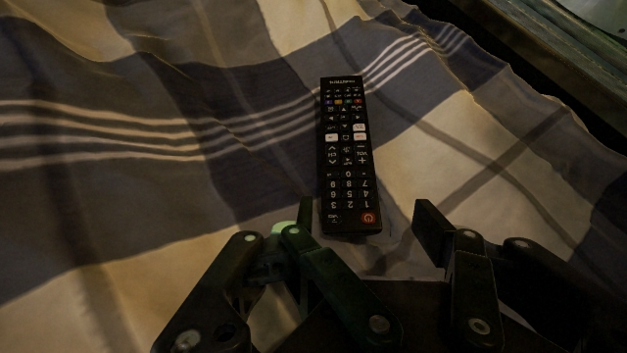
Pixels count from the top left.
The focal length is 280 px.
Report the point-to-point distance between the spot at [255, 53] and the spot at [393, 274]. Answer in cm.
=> 25.1 centimetres
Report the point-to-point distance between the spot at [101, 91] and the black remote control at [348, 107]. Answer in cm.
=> 18.0 centimetres
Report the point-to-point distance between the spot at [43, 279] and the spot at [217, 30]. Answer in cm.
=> 24.7 centimetres
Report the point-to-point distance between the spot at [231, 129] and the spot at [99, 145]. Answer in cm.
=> 9.3 centimetres
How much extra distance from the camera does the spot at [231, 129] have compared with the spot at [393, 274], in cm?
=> 3.5 centimetres
